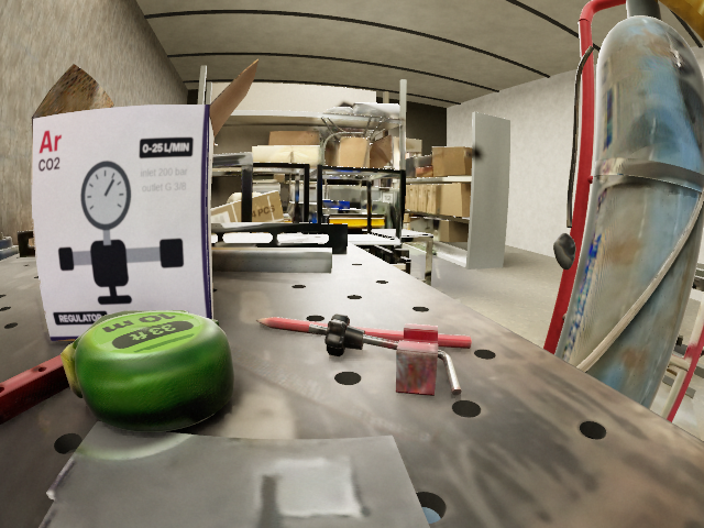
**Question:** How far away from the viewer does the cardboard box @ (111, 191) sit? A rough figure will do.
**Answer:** 19 centimetres

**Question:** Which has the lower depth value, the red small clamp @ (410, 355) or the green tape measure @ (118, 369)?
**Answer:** The green tape measure

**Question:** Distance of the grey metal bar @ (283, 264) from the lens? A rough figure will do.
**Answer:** 44 centimetres

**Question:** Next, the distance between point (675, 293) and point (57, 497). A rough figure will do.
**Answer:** 62 centimetres

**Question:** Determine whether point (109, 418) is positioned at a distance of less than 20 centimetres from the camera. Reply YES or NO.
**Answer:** YES

